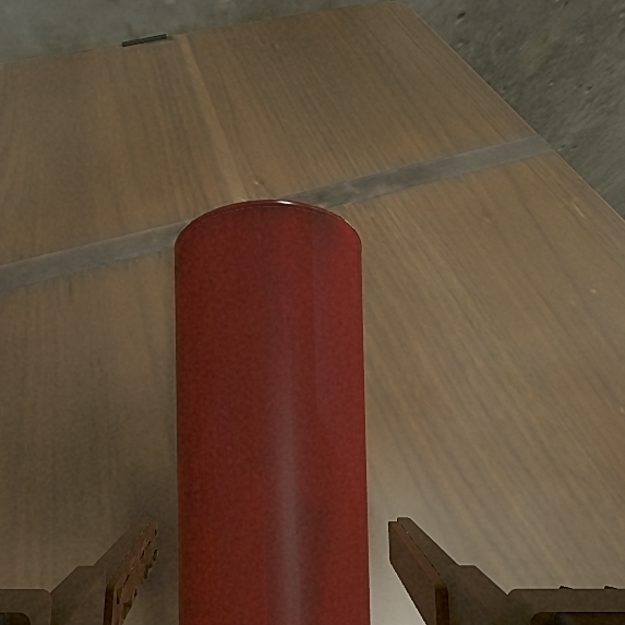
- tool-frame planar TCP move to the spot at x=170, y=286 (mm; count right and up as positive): [-56, +95]
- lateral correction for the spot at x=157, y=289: left
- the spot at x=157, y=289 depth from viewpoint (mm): 209
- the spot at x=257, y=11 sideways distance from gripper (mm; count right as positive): -11
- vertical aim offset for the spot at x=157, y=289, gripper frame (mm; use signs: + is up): +93
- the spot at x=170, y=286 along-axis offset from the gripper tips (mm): 77
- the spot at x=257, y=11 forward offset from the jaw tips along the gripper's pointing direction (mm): 176
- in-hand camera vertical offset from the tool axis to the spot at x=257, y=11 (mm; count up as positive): +363
